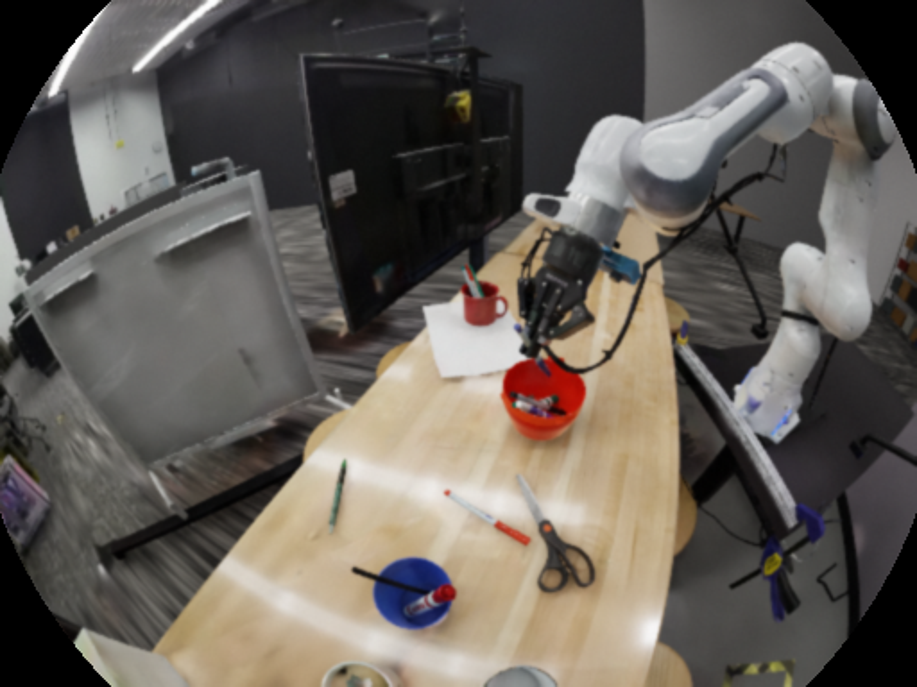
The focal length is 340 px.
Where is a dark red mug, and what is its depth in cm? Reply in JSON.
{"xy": [486, 306], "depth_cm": 76.1}
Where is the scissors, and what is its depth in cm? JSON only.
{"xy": [556, 562], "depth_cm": 35.4}
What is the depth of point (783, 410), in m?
0.45
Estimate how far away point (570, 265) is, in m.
0.39
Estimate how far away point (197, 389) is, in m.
1.22
